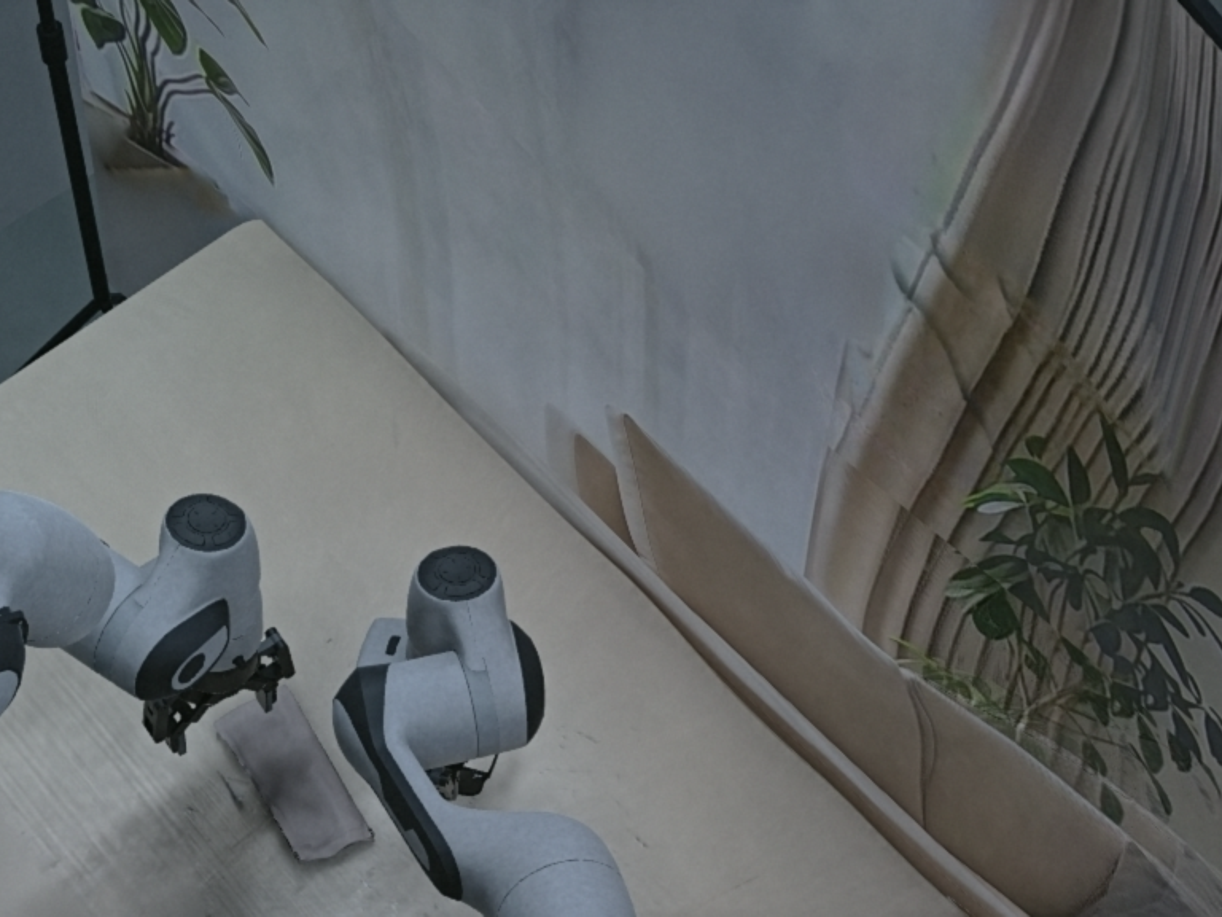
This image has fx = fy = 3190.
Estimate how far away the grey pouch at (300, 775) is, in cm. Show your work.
True size: about 7.4 cm
Edges: (262, 799), (329, 759)
Size in pixels = sqrt((329 - 262)^2 + (799 - 759)^2) = 78 px
Distance = focal length * true size / size in pixels = 3190 * 7.4 / 78 = 302.6 cm
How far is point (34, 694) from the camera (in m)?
3.11
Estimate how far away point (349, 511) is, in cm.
325.6
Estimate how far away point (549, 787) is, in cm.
307.8
